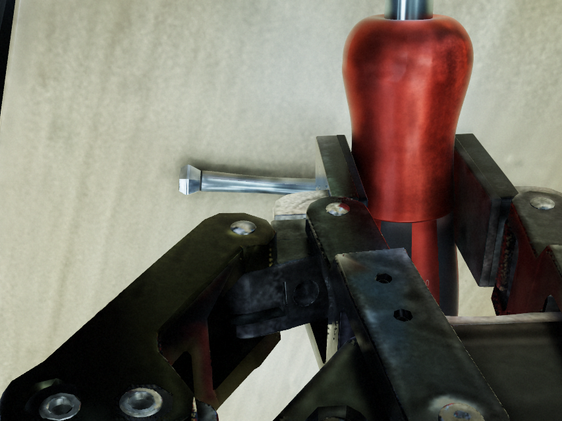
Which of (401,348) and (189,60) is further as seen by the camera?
(189,60)

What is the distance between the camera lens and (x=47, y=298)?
0.886ft

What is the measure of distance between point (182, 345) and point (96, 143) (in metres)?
0.154

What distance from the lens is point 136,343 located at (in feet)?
0.305

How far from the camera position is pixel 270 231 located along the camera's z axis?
121 millimetres

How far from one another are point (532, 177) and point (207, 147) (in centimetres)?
12.2

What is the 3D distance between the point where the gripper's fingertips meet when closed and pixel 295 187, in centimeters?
7.4

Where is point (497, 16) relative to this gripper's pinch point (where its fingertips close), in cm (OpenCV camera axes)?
(4.4, -5.5, 5.2)

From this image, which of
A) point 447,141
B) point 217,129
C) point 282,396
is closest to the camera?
point 447,141

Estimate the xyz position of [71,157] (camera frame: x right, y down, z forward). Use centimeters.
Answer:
(-7.5, -1.9, 24.2)

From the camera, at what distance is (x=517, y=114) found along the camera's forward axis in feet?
0.793

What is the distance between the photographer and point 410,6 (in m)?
0.143

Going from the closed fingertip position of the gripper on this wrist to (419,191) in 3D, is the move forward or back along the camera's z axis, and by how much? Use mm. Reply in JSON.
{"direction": "back", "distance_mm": 23}

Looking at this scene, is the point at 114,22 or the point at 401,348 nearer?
the point at 401,348

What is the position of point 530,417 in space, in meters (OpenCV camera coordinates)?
(0.031, 0.026, 0.083)

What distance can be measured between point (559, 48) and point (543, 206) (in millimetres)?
126

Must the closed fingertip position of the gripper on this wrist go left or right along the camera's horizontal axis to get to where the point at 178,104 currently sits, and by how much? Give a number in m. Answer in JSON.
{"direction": "left", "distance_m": 0.064}

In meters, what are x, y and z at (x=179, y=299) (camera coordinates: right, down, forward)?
(-0.015, 0.013, 0.102)

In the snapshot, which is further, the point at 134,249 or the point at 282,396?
the point at 282,396

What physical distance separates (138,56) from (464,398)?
0.179m

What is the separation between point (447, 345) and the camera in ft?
0.282

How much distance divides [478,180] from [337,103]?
0.101 m

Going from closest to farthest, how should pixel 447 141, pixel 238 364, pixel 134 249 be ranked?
pixel 238 364, pixel 447 141, pixel 134 249

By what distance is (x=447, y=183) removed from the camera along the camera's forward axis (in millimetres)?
154

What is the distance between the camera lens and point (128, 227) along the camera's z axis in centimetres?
25.7

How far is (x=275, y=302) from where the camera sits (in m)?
0.124
